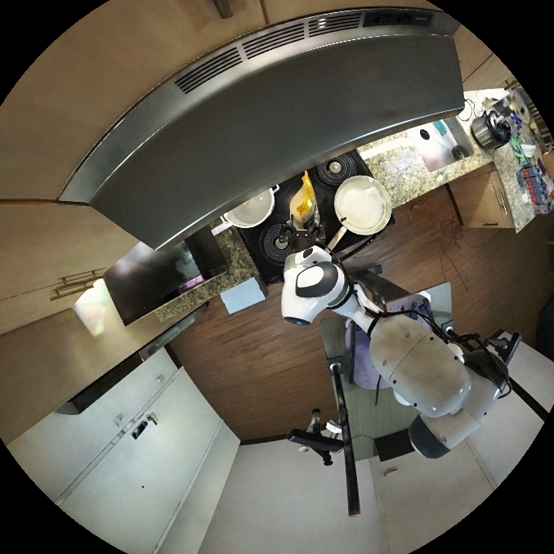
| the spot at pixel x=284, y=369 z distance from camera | 221.3 centimeters. |
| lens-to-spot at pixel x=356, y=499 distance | 28.9 centimeters. |
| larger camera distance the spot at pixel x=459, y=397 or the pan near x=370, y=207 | The pan near x=370, y=207. |
